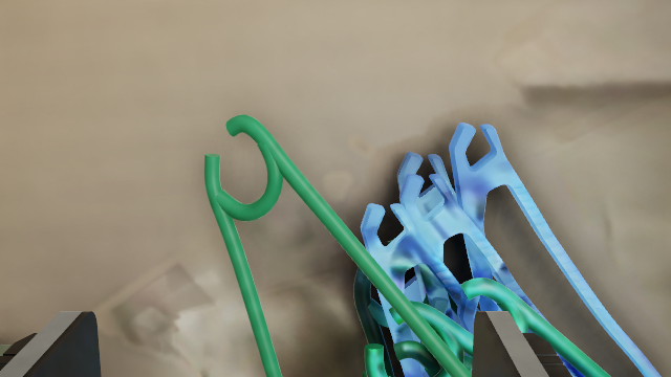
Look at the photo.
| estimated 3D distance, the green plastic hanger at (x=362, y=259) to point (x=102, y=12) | 16.8 cm. |
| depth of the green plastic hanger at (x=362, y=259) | 29.8 cm. |
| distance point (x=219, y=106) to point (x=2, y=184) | 11.7 cm. |
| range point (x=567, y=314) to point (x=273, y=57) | 19.6 cm. |
